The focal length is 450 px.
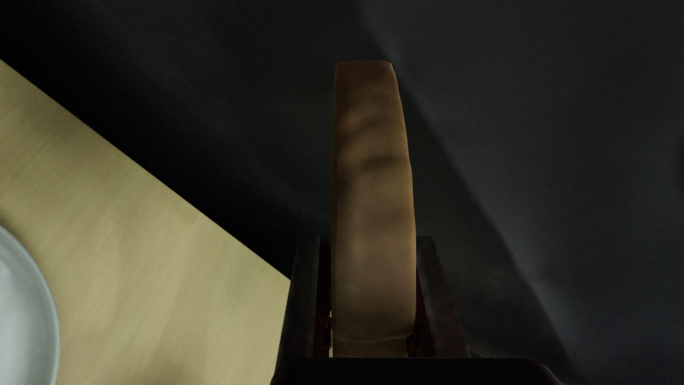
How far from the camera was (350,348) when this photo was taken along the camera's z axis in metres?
0.103

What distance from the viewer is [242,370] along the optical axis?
42.2cm

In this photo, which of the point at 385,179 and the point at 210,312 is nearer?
the point at 385,179

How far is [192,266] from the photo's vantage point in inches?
15.01

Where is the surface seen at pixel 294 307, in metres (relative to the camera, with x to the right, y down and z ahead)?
(-0.010, 0.024, 0.094)

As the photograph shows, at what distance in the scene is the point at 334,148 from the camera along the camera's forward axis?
101 mm

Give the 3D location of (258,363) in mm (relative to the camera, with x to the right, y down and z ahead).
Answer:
(-81, 164, 438)

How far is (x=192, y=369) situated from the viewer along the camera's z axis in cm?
38.1

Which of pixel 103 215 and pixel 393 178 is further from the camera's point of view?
pixel 103 215

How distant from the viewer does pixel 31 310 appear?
277mm

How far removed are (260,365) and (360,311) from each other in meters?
0.387

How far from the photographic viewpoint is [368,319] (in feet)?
0.298

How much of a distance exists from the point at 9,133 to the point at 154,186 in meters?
0.100

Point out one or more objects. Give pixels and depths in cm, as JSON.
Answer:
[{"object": "bread slice", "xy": [367, 154], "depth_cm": 9.9}]

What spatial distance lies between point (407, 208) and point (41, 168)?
0.951ft

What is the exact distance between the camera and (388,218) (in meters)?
0.091

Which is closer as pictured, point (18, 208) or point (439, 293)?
point (439, 293)

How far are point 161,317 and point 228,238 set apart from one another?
8.6cm
